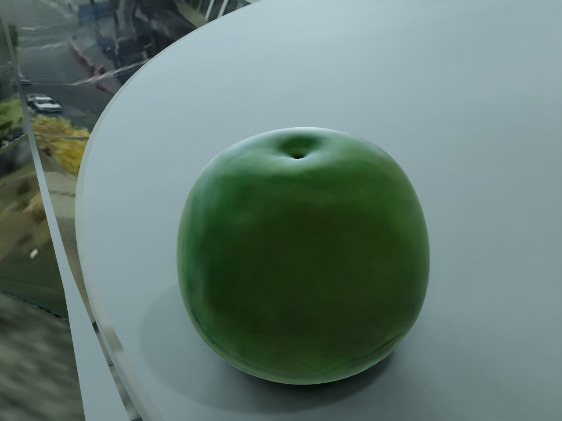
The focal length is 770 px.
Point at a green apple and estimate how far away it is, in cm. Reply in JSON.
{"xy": [303, 237], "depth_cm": 20.4}
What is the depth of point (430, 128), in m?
0.420
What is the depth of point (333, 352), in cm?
21.5
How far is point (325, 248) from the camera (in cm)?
20.4
